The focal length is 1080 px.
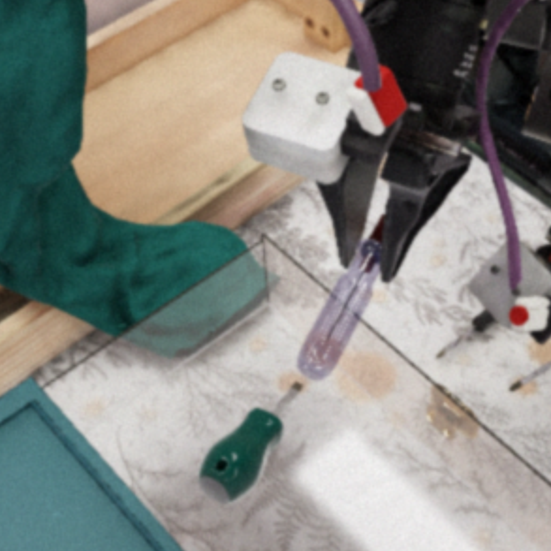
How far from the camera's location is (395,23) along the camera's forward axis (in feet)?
1.58

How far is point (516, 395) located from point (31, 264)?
364 mm

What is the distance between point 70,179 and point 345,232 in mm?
320

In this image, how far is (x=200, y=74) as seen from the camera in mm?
1030

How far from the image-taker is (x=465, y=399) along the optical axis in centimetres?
79.8

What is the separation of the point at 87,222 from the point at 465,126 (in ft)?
1.30

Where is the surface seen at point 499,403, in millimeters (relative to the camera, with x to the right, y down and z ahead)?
(167, 95, 795)

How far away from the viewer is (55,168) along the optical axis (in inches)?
28.38

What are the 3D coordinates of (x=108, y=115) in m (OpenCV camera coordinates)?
(-0.152, -0.146, 0.998)

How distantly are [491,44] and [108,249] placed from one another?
1.266 feet

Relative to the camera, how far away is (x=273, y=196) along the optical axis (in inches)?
36.31

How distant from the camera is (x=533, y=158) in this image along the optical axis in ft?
3.13

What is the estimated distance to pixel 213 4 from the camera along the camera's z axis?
1.07 metres

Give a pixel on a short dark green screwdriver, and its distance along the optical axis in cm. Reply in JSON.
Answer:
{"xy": [254, 439], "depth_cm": 65.1}

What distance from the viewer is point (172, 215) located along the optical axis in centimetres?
85.4
